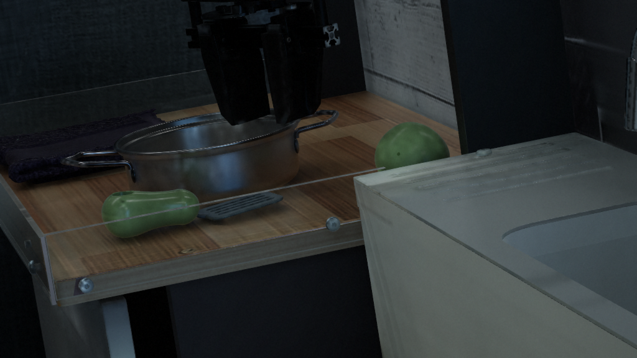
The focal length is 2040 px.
The estimated depth of the surface at (158,154) from the camera is 1004 mm.
The distance between the lens and the surface at (223,333) is 933 mm.
From where the picture was taken, the surface at (448,45) is about 944 mm away.
From the camera's viewpoint, the farther of the surface at (152,317) and the surface at (231,53) is the surface at (152,317).
Seen from the camera, the surface at (145,306) lies at a depth of 1273 mm.
